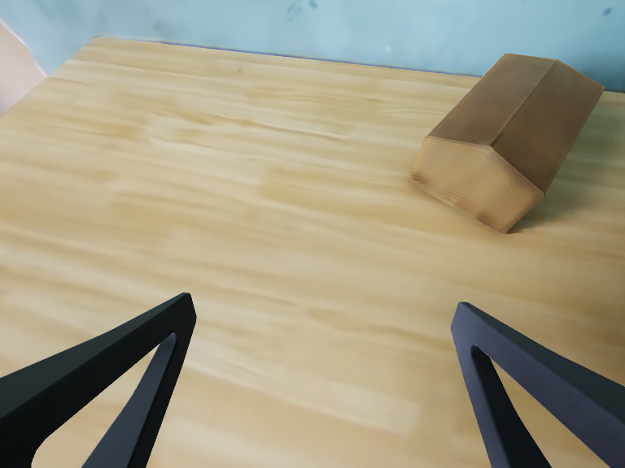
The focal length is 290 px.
(1) Is the gap between the camera and the small brown cardboard carton seen at (523, 130) smaller than 3 in?
1) No 2) Yes
Solution: 1
(2) What's the range from the camera to the spot at (595, 102)?
1) 15.8 in 2) 2.9 in 3) 5.1 in 4) 9.0 in
Solution: 4
(3) Please report the distance between the lens and the spot at (515, 149).
1) 2.0 in 2) 7.5 in 3) 3.8 in
Solution: 2
(4) how far apart the small brown cardboard carton seen at (523, 130) and the spot at (505, 121)
Measure in inches.
Solution: 0.5 in
(5) Not the pixel distance, the real one: how far is the spot at (500, 202) from the spot at (570, 144)?
1) 1.3 in 2) 1.8 in 3) 2.5 in
Solution: 3
(6) Depth of the spot at (543, 377) from the viewer?
1) 5.2 in 2) 0.6 in 3) 2.6 in 4) 1.3 in
Solution: 3
(7) The spot at (500, 202) nearer to the lens than the spot at (513, 431)?
1) No 2) Yes
Solution: 1
